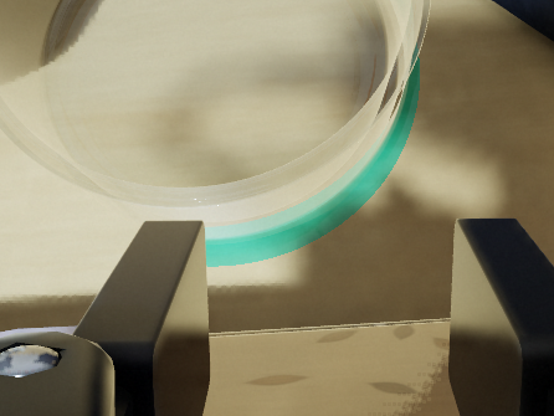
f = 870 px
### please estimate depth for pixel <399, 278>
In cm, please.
31.1

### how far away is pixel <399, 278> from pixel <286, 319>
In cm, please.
4.3

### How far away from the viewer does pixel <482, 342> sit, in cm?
8.5

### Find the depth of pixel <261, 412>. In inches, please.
6.6

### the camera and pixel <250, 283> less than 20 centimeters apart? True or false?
false

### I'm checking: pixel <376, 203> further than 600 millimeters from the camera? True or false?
false

